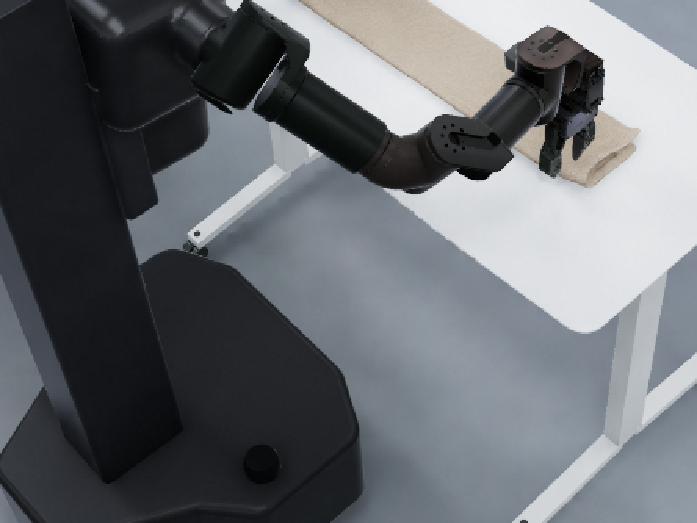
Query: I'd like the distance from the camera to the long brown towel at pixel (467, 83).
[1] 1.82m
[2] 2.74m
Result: 2
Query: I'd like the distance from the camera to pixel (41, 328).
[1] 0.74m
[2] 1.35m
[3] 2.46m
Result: 3
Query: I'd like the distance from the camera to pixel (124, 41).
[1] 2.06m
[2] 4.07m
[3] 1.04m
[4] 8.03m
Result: 1
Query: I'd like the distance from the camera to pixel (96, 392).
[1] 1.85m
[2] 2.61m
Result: 2
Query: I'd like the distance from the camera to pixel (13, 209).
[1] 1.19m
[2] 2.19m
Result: 2
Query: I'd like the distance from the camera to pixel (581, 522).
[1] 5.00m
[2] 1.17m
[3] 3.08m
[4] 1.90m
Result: 3
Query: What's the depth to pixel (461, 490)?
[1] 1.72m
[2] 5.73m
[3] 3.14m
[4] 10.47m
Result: 3
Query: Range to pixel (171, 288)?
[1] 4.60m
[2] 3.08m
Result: 2
